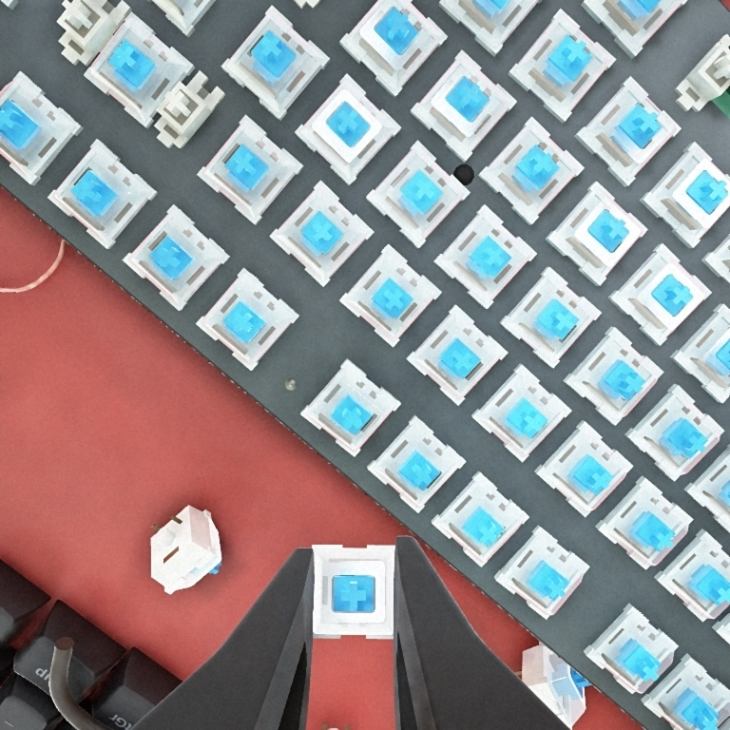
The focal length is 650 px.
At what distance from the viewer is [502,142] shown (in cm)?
13.3

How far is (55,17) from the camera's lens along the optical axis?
0.13 metres

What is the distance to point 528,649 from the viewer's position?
0.561 ft

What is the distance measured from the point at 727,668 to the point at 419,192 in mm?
131

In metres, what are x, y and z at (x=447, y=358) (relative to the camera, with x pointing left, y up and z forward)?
(-0.017, 0.001, 0.132)

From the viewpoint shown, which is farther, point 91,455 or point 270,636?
point 91,455

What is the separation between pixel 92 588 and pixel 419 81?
14.8 cm

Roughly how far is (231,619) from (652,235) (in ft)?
0.46

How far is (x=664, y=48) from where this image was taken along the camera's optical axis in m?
0.13

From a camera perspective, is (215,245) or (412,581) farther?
(215,245)

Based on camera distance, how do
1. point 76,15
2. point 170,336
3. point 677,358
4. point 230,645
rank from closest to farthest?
1. point 230,645
2. point 76,15
3. point 677,358
4. point 170,336

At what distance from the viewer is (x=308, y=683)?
10.3 cm

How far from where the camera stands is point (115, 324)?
0.518 feet

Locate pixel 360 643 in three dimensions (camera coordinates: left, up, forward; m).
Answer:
(0.001, -0.074, 0.172)

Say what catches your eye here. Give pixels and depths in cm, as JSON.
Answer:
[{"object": "usb cable", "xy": [61, 699], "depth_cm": 15.5}]

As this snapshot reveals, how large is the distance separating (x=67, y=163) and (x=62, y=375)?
5.5 centimetres

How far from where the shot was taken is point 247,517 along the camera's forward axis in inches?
6.53

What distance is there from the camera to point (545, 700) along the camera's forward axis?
6.24 inches
